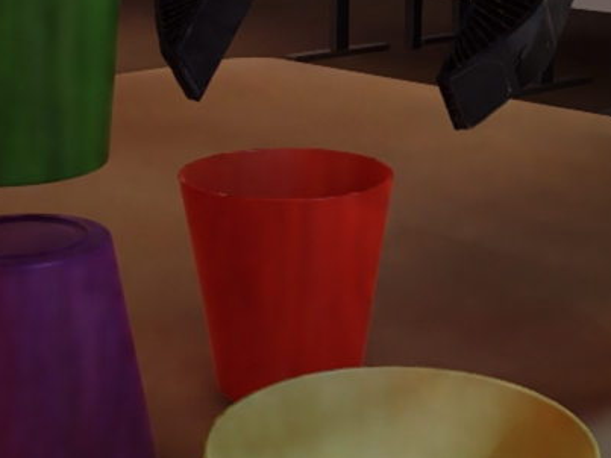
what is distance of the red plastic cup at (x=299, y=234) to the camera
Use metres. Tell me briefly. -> 0.409 m or so.
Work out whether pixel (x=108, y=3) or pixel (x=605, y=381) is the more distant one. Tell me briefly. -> pixel (x=605, y=381)
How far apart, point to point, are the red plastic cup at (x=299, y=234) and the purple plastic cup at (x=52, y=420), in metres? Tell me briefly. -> I'd say 0.105 m.
